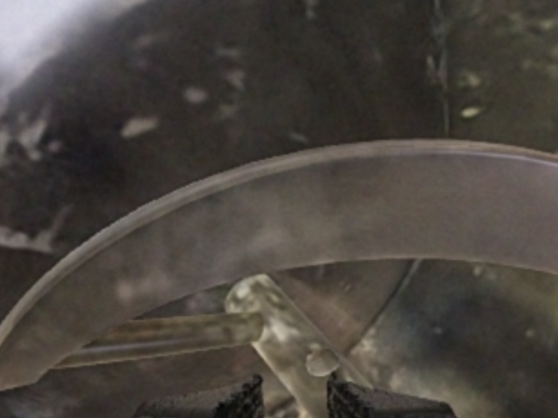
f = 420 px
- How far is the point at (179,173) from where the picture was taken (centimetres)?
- Looks like 18.0 cm.
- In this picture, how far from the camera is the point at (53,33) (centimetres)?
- The depth is 11.8 cm.
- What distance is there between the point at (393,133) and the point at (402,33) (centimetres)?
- My estimate is 6.4 cm.
